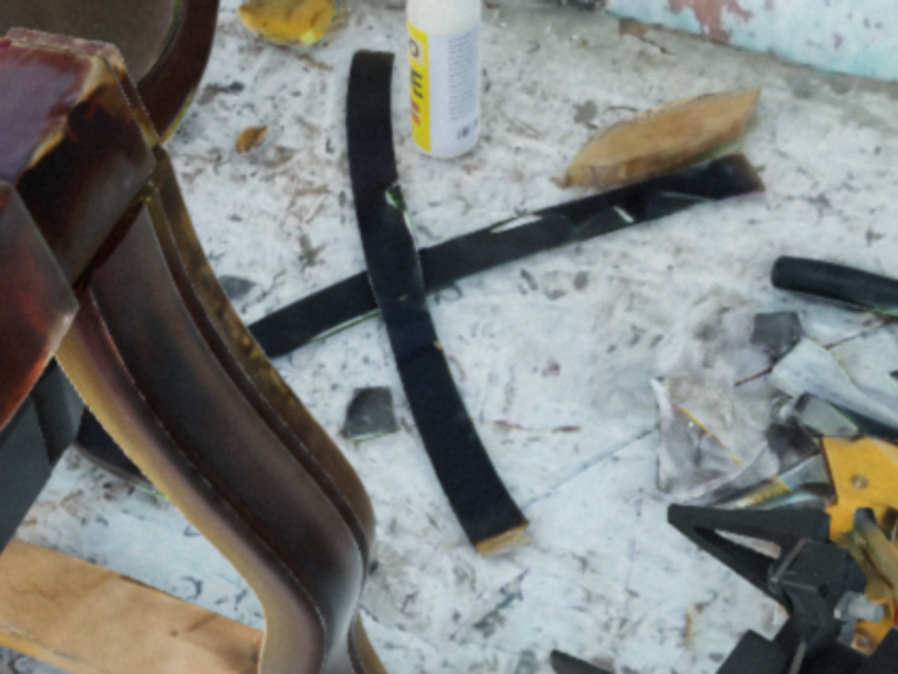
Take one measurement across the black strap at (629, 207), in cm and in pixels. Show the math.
Real size ~ 26.8 cm
Edge pixels: (422, 271), (754, 169)
Size in pixels = sqrt((754 - 422)**2 + (271 - 169)**2) = 347 px
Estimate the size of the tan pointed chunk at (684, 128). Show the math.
Real size ~ 16.2 cm
Edge pixels: (567, 166), (756, 105)
Size in pixels = sqrt((756 - 567)**2 + (166 - 105)**2) = 199 px
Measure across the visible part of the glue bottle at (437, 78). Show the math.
Real size ~ 5.3 cm
Edge pixels: (409, 78), (479, 78)
Size in pixels = 479 - 409 = 70 px
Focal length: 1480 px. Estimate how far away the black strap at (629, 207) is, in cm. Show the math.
Depth = focal length * real size / size in pixels = 1480 * 26.8 / 347 = 114.3 cm
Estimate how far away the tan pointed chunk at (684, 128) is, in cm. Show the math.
Depth = focal length * real size / size in pixels = 1480 * 16.2 / 199 = 120.5 cm
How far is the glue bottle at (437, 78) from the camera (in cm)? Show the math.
Depth = focal length * real size / size in pixels = 1480 * 5.3 / 70 = 112.1 cm
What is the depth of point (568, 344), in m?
1.061
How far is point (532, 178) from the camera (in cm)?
115.9
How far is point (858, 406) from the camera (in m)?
0.990
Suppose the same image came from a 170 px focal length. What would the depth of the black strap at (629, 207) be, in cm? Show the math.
Depth = focal length * real size / size in pixels = 170 * 26.8 / 347 = 13.1 cm
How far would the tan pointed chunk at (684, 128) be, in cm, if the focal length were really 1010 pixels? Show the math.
Depth = focal length * real size / size in pixels = 1010 * 16.2 / 199 = 82.2 cm
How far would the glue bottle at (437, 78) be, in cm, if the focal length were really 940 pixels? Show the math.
Depth = focal length * real size / size in pixels = 940 * 5.3 / 70 = 71.2 cm
